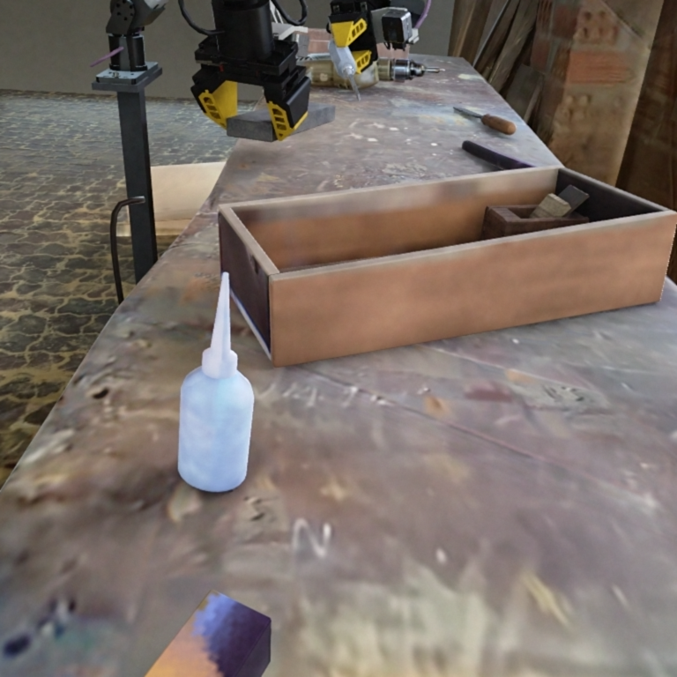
width check, the white glue bottle at x=204, y=399 vs 0.047 meters: is it wider
(A) No
(B) Yes

(A)

I'd like the distance from the camera to the sharpening stone at x=247, y=122.
(A) 0.366 meters
(B) 1.479 meters
(C) 0.735 meters

(C)

